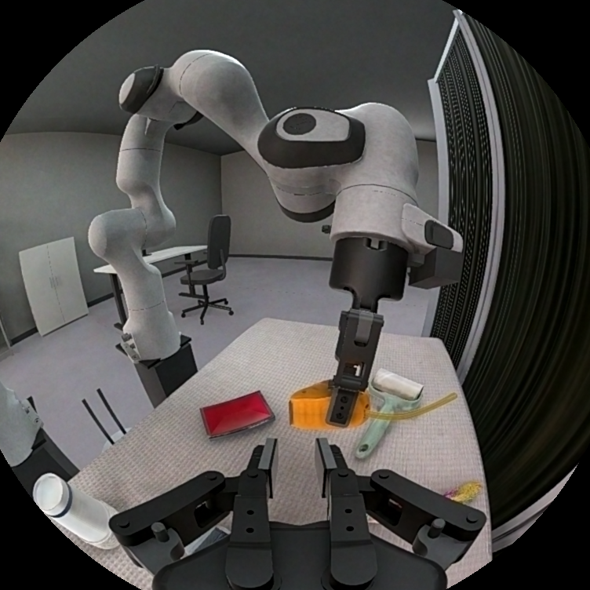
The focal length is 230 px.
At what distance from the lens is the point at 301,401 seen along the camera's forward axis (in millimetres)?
191

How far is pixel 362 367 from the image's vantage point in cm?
17.5

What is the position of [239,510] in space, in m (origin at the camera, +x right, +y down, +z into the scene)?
(-0.019, 0.074, 0.052)

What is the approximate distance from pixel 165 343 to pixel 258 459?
531mm

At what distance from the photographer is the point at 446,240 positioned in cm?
16.9

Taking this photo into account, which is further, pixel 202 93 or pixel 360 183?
pixel 202 93

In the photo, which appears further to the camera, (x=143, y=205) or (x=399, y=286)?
(x=143, y=205)

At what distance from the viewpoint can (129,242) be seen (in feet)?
1.313

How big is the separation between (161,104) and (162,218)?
27.8 cm

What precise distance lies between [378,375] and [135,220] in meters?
0.618

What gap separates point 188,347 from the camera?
23.43 inches

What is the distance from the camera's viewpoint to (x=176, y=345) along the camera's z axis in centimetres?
55.6

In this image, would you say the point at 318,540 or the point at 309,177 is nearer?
the point at 318,540

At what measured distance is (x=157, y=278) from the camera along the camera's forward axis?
19.47 inches

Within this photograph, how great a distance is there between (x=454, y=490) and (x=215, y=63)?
26.53 inches

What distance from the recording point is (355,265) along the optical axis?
18.6 centimetres

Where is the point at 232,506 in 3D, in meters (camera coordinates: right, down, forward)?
(-0.028, 0.097, 0.070)
